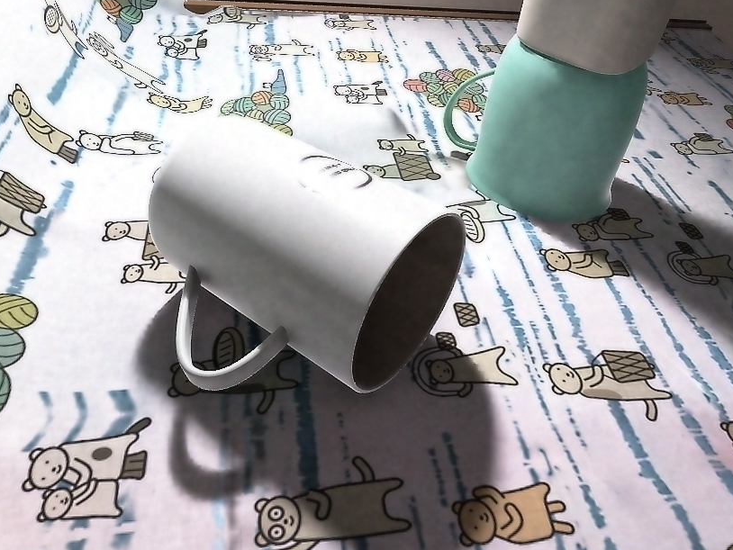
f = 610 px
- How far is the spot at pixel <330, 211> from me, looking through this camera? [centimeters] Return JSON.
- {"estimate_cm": 22.0}
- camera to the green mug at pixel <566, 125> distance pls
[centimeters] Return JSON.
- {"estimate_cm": 31.8}
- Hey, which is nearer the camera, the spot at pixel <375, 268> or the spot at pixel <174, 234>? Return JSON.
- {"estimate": "spot at pixel <375, 268>"}
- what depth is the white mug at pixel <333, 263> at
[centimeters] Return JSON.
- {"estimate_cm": 21.2}
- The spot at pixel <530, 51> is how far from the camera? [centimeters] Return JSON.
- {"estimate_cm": 31.7}
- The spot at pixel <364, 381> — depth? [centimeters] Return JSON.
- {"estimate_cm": 25.0}
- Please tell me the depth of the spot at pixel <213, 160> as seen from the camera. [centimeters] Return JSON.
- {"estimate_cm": 24.4}
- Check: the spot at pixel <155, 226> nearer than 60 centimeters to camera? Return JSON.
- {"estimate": true}
